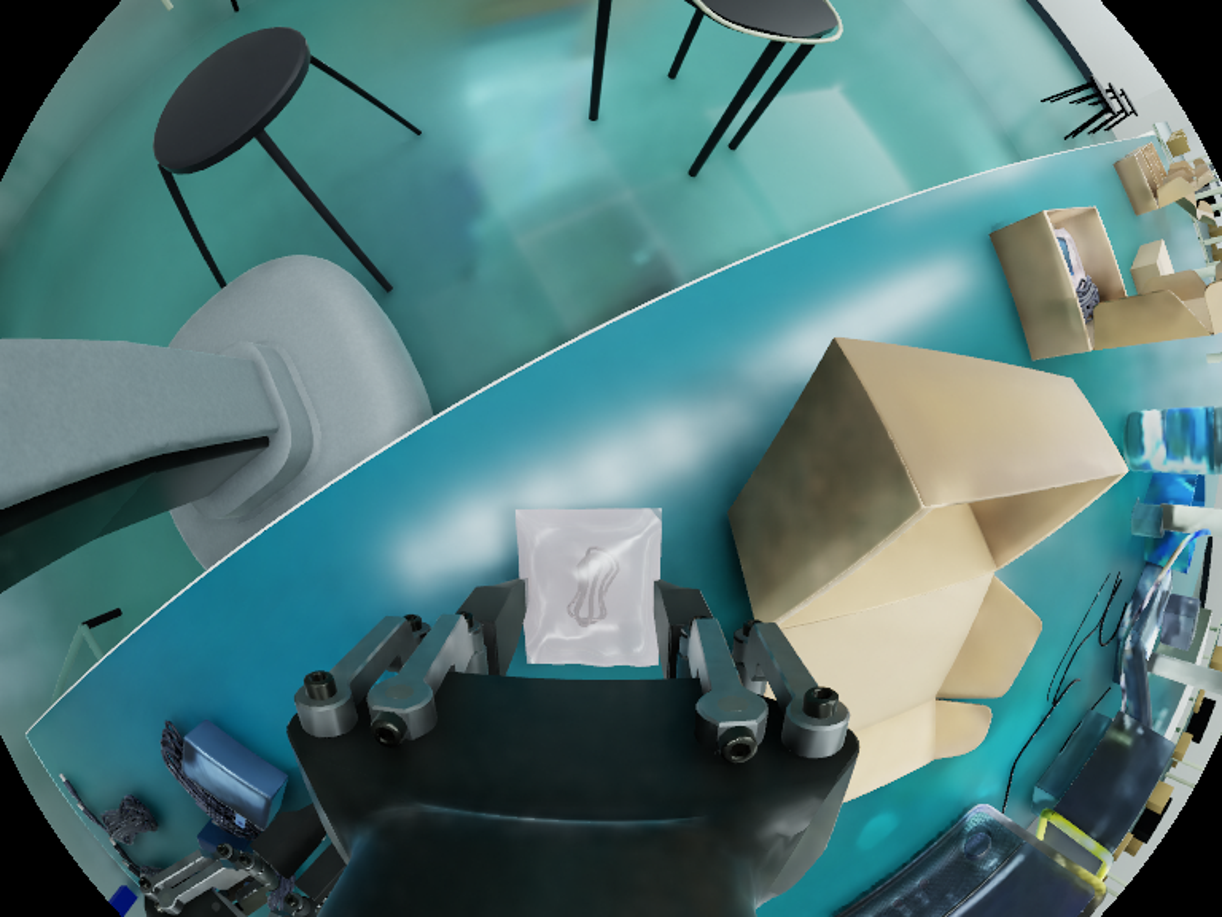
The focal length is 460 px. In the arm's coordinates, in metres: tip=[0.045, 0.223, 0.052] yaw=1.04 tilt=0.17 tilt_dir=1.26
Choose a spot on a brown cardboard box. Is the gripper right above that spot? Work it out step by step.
Brown cardboard box: at (864, 572)
Going straight down, the gripper lands at: (586, 578)
Gap right in the image ≈ 0.122 m
Gap up in the image ≈ -0.001 m
Image right, in the arm's axes = (cos(yaw), sin(yaw)) = (cos(1.04), sin(1.04)) = (0.506, 0.862)
Image up, in the arm's axes = (-sin(yaw), cos(yaw)) = (-0.862, 0.506)
Move = gap right × image right + gap up × image up = 0.122 × (0.506, 0.862) + (-0.001) × (-0.862, 0.506) = (0.063, 0.105) m
Target = tip + move = (0.045, 0.223) + (0.063, 0.105) = (0.108, 0.328) m
Length of the move = √(0.063² + 0.105²) = 0.122 m
Lined up (within 0.02 m)? 0.122 ≥ 0.02, so no
